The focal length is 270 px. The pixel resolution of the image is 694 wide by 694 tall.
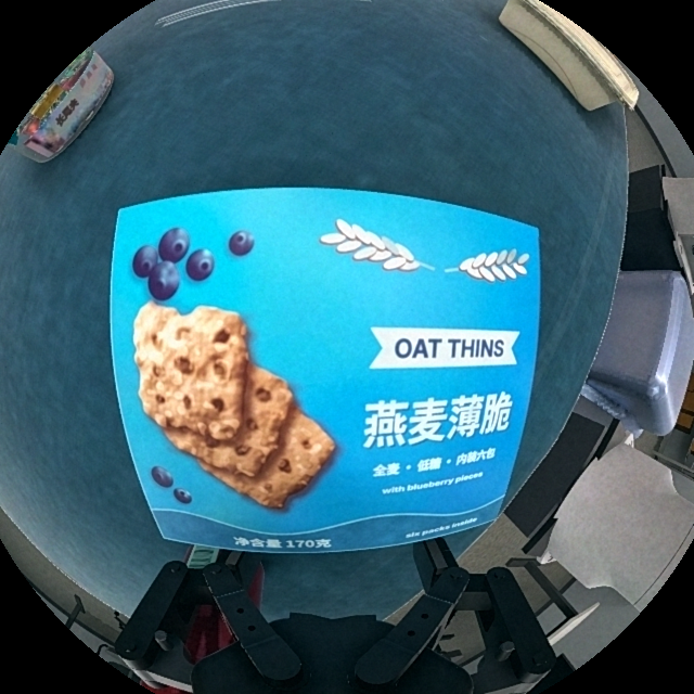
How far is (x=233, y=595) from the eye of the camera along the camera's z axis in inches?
2.47

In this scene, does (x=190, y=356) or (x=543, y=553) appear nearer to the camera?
(x=190, y=356)

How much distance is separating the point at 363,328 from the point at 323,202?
1.57 inches

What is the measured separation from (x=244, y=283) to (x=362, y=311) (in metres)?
0.04

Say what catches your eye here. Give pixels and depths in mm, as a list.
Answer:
- blue cookie box [255,368]: 78 mm

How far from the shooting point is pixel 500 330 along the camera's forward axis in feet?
0.28

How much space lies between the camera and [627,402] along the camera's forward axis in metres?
0.24

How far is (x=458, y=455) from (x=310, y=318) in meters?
0.07

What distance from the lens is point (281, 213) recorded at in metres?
0.07

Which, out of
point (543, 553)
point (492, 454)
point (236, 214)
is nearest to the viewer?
point (236, 214)

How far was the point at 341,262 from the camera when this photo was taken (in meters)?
0.08

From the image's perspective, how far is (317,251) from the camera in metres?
0.07

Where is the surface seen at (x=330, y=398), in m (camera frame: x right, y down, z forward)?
(-0.005, 0.016, 0.082)

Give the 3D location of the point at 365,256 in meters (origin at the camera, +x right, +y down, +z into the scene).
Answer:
(0.006, -0.027, 0.077)

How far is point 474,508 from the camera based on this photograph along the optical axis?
0.323 feet

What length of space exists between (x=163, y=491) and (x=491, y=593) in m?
0.13

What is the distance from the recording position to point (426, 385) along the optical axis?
0.281ft

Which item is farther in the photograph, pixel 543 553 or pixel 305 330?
pixel 543 553
